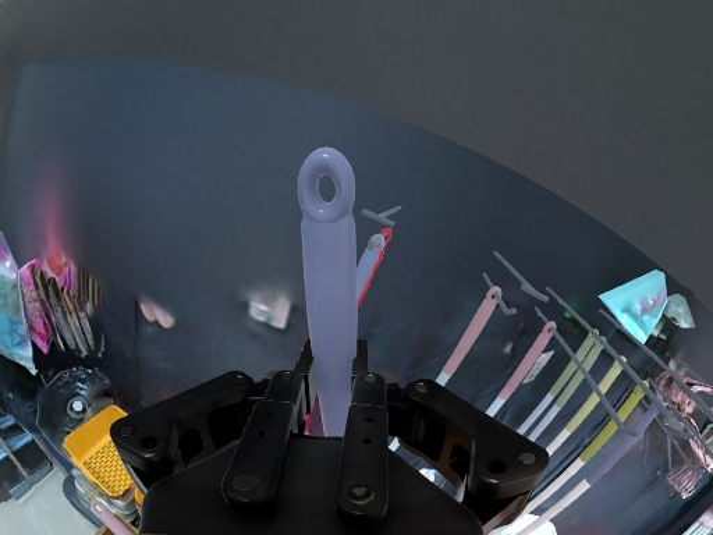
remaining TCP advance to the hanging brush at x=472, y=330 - 10 inches
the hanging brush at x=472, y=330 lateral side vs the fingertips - right
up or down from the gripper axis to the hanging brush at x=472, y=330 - down
